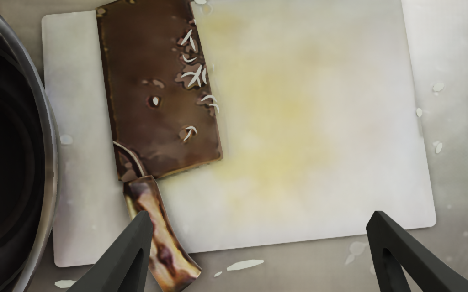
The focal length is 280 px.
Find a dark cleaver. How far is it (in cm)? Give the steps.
Pixel: (144, 59)
Endpoints: (114, 151), (219, 135)
Apparent size = √((219 - 114)² + (151 - 135)²) = 106 px
True size ≈ 11.3 cm
Depth = focal length × true size / apparent size = 280 × 11.3 / 106 = 29.8 cm
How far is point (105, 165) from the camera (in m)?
0.301
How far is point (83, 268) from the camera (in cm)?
29.9
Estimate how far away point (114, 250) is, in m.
0.096
